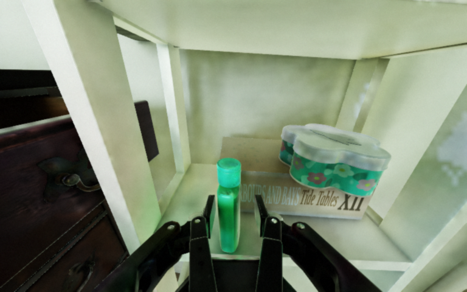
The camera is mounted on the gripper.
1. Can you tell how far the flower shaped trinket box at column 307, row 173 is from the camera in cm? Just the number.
15.6
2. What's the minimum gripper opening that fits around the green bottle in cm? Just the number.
2.3
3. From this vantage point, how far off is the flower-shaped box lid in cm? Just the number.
14.3
